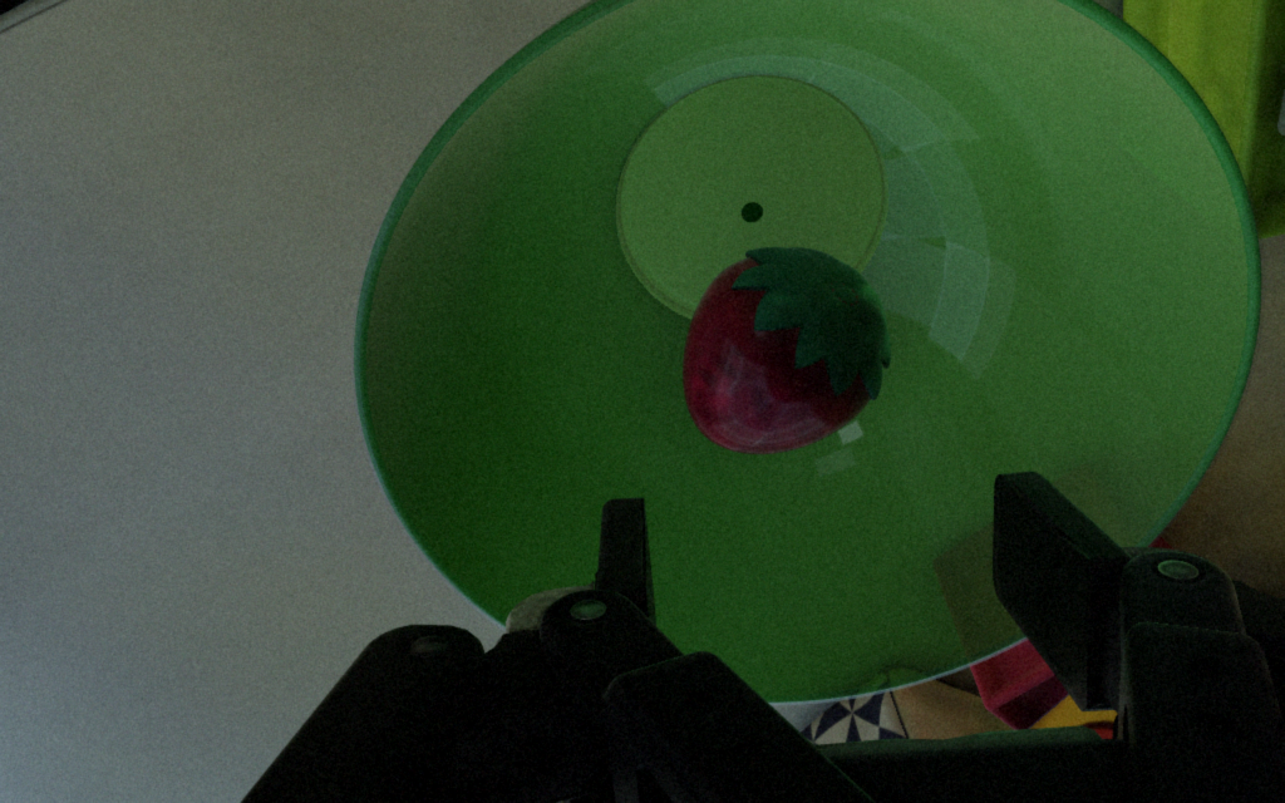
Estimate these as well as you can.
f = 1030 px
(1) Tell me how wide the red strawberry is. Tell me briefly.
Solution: For the red strawberry, the width is 46 millimeters.
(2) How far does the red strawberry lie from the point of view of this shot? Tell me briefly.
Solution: From where the picture was taken, the red strawberry is about 223 millimeters away.
